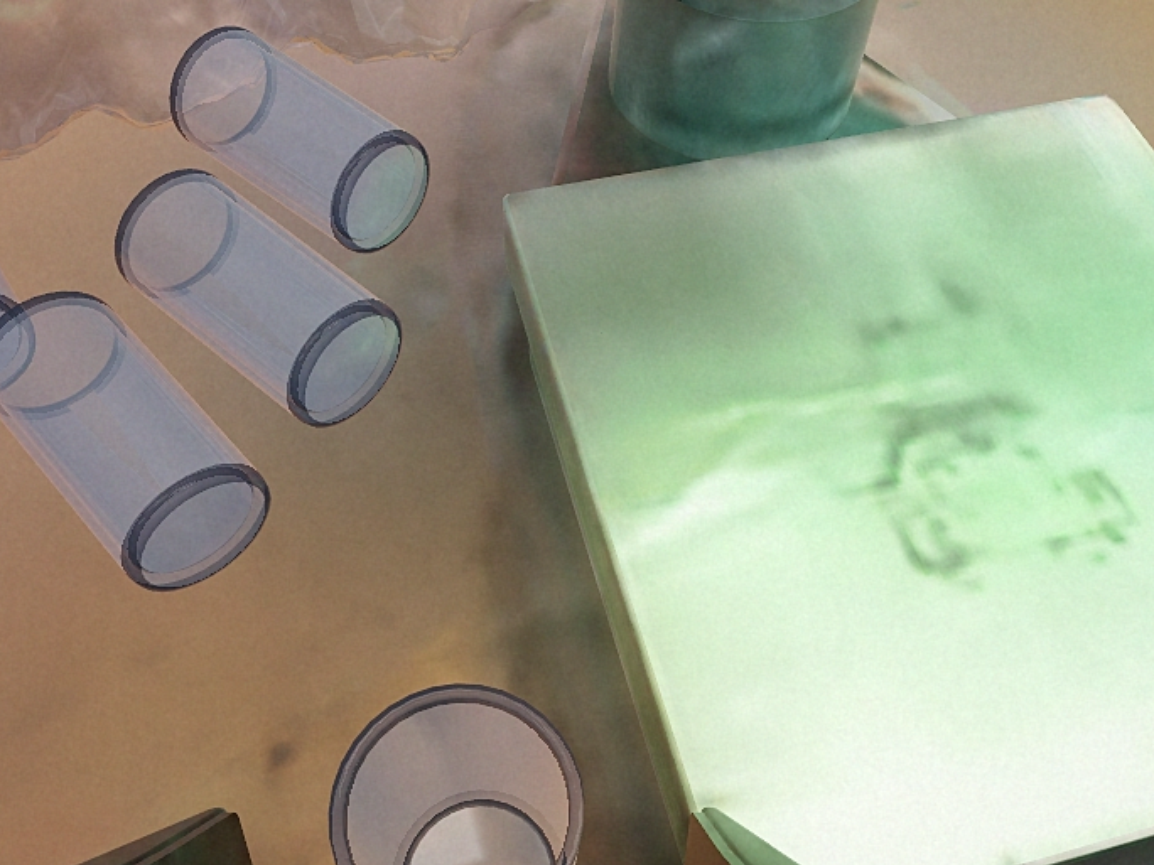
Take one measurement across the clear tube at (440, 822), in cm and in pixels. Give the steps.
Real span ≈ 2.9 cm
Endpoints: (330, 798), (576, 853)
Span in the image = √((576 - 330)² + (853 - 798)²) = 252 px
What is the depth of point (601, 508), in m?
0.152
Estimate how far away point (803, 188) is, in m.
0.187
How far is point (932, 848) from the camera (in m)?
0.128
